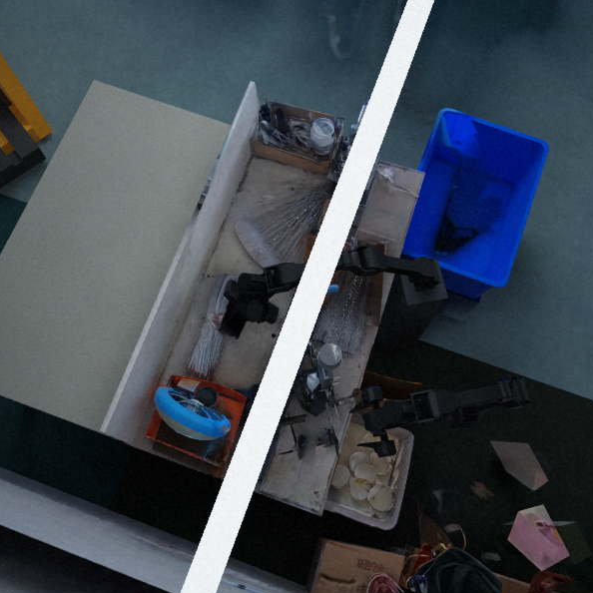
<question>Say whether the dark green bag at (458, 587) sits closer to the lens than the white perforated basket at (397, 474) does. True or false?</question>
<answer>true</answer>
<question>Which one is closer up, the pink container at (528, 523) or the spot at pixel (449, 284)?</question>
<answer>the pink container at (528, 523)</answer>
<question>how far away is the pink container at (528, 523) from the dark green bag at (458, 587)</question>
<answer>0.30 meters</answer>
